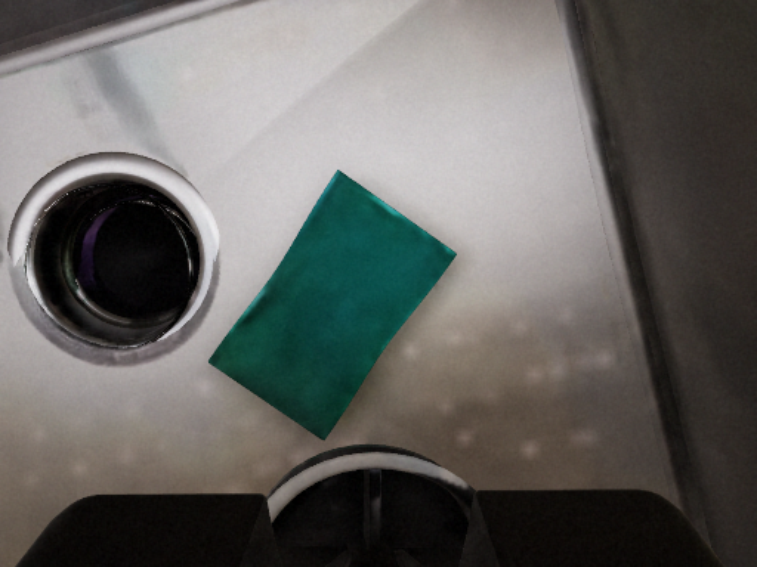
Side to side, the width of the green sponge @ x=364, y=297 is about 6 centimetres.
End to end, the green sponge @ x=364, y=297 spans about 11 centimetres.
